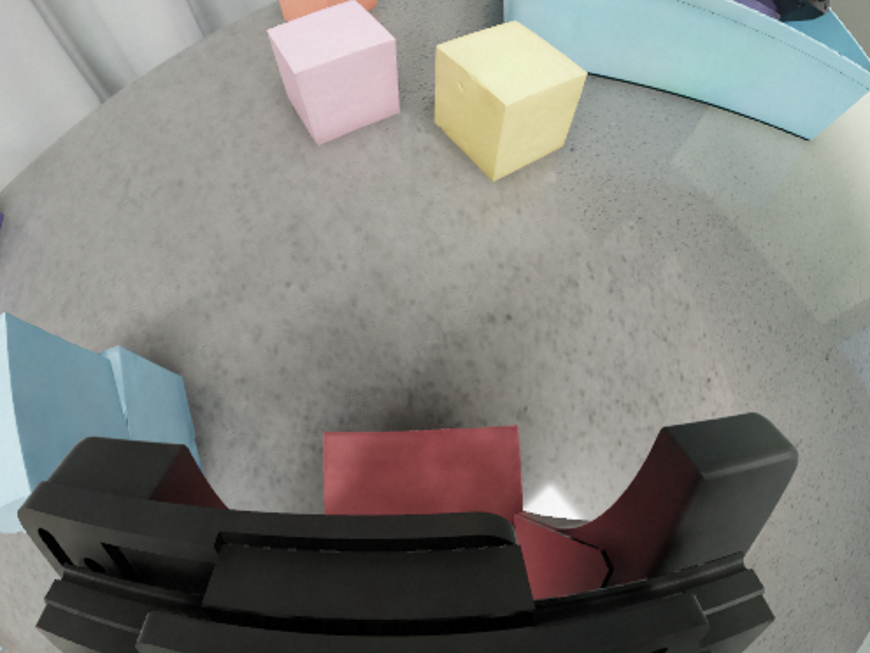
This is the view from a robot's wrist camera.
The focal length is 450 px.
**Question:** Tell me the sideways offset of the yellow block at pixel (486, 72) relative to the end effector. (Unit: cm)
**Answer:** 3.7 cm to the right

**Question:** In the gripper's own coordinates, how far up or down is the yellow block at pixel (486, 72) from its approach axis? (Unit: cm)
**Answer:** 15.9 cm up

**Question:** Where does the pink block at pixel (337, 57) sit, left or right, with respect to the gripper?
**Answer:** left

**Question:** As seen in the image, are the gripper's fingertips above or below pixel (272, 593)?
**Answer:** above

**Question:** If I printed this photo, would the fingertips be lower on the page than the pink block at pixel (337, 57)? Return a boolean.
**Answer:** true

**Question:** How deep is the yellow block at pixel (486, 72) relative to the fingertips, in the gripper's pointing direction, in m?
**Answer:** about 0.127 m

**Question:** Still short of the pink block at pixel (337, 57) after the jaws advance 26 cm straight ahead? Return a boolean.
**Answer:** false

